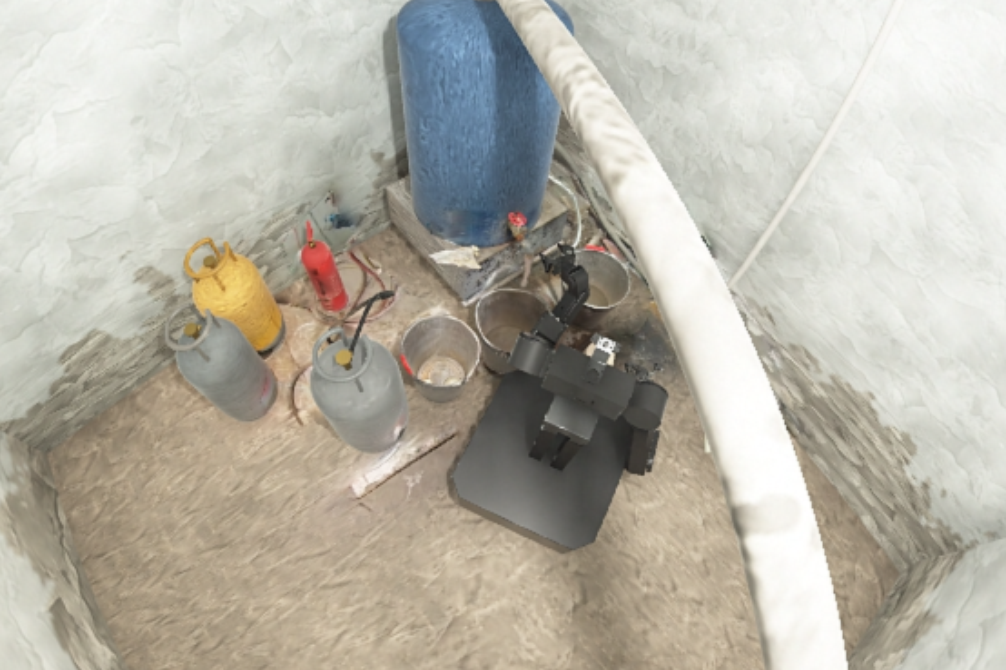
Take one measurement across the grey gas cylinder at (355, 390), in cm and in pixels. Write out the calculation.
Physical size ≈ 32.8 cm
Edge pixels: (322, 413), (397, 363)
Apparent size = √((397 − 322)² + (413 − 363)²) = 90 px
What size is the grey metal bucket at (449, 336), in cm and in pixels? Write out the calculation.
Physical size ≈ 34.5 cm
Edge pixels: (419, 390), (455, 318)
Apparent size = √((455 − 419)² + (390 − 318)²) = 80 px
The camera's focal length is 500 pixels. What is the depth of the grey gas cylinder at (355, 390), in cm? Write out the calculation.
Depth = focal length × physical size / apparent size = 500 × 32.8 / 90 = 182.2 cm
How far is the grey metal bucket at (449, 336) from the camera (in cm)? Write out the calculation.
Depth = focal length × physical size / apparent size = 500 × 34.5 / 80 = 215.6 cm
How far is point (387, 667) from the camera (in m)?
1.722
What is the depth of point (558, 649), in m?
1.738
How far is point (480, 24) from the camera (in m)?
1.341
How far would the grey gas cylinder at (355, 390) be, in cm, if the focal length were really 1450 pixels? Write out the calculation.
Depth = focal length × physical size / apparent size = 1450 × 32.8 / 90 = 528.4 cm
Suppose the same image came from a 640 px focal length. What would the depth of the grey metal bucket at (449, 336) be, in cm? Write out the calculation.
Depth = focal length × physical size / apparent size = 640 × 34.5 / 80 = 276.0 cm
